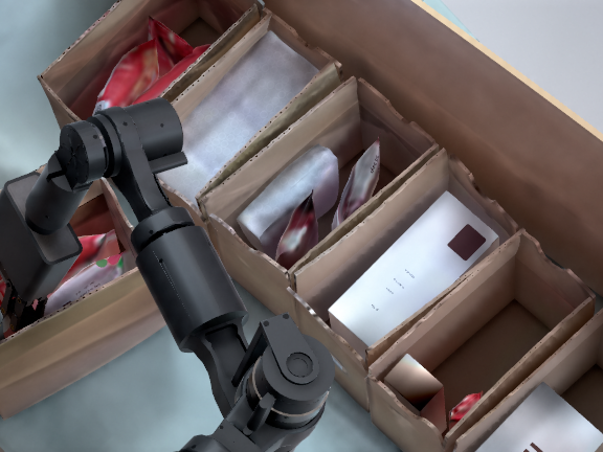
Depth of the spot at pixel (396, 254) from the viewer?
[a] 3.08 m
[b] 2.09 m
a
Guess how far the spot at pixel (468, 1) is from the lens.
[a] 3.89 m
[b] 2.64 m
a
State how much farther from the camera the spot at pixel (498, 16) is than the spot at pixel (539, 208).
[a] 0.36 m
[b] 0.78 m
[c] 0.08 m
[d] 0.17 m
b
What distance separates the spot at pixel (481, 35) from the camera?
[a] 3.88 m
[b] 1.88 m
a
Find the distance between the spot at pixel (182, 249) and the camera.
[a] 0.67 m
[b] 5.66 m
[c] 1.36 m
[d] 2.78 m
d
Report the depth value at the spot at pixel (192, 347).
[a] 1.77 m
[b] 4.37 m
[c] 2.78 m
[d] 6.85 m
c
